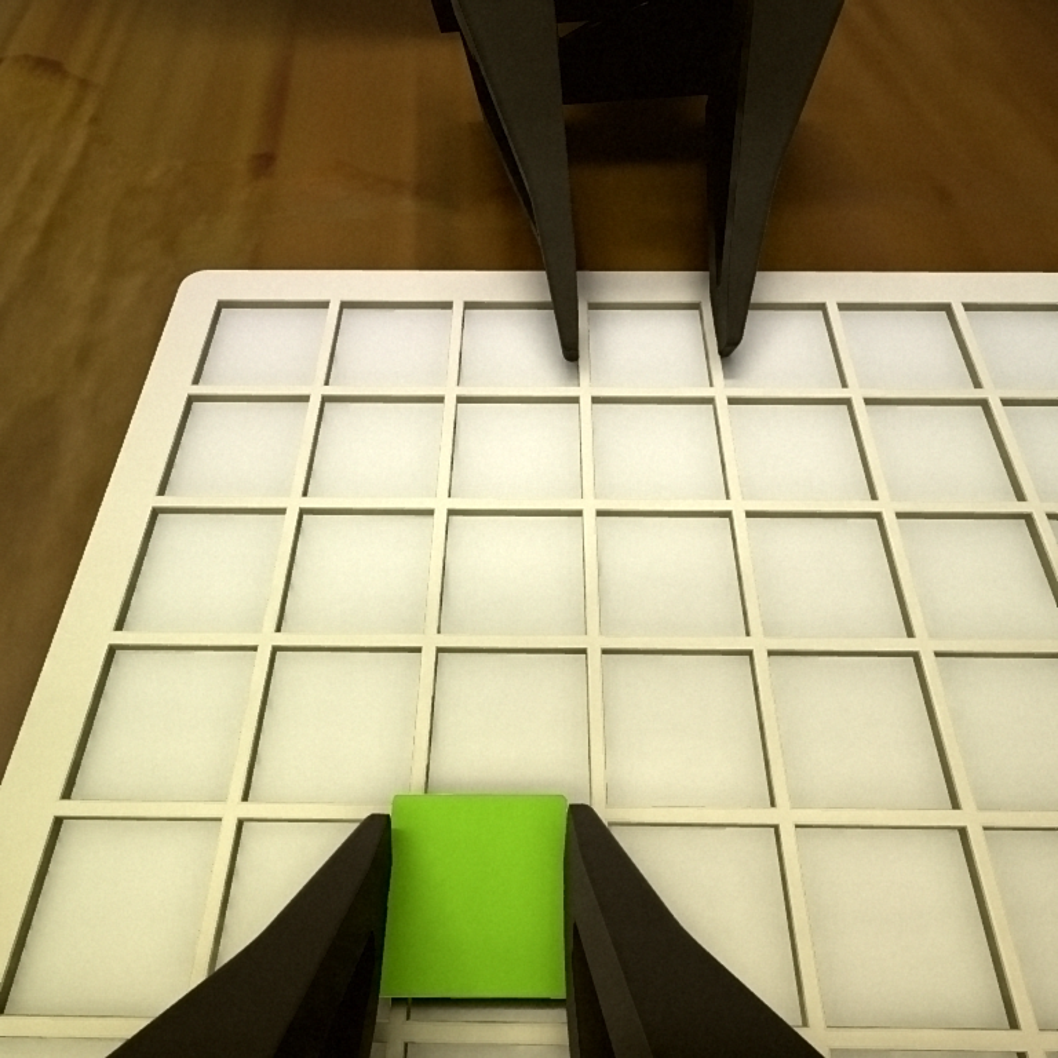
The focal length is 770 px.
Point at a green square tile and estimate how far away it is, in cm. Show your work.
Position in the image: (498, 927)
Opposite edges: (388, 895), (563, 896)
Size in pixels = sqrt((563 - 388)^2 + (896 - 895)^2) = 175 px
Real size ≈ 2.4 cm
Depth = focal length * real size / size in pixels = 770 * 2.4 / 175 = 10.6 cm
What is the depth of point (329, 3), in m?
0.271
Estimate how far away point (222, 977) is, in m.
0.067
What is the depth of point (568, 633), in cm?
14.3
